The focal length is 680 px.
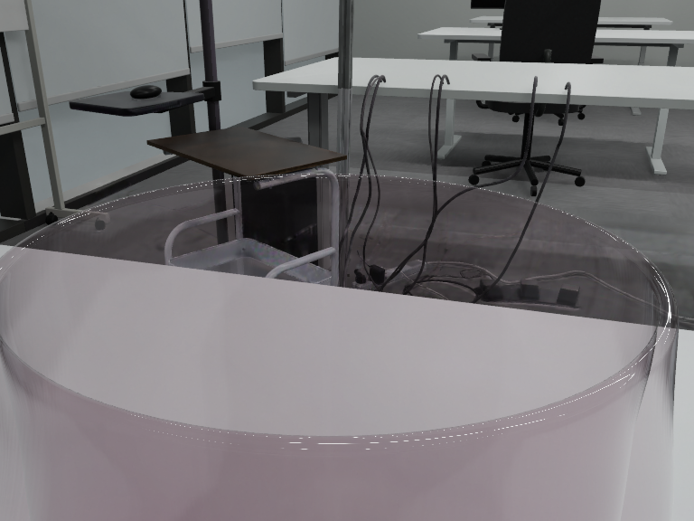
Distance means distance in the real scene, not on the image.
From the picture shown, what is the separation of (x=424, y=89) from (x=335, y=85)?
26.3 cm

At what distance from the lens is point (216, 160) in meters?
1.475

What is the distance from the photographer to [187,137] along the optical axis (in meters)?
1.684

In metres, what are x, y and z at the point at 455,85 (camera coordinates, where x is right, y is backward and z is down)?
(0.315, -1.974, -0.507)

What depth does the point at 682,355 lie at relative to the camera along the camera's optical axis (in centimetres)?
52.5

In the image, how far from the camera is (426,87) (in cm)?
193.9

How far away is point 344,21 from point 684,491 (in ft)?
5.508

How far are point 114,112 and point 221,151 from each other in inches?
11.80

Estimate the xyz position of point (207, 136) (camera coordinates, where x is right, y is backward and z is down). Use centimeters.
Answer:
(-34.8, -169.7, -31.0)

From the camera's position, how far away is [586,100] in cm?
179.2

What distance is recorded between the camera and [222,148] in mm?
1575

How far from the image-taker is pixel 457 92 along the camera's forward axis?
1887 millimetres

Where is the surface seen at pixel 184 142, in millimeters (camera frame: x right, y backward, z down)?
(-388, -1628, -282)

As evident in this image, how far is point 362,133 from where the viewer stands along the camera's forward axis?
73.90 inches

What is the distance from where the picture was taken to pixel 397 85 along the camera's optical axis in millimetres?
1977

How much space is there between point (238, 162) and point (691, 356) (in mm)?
1102
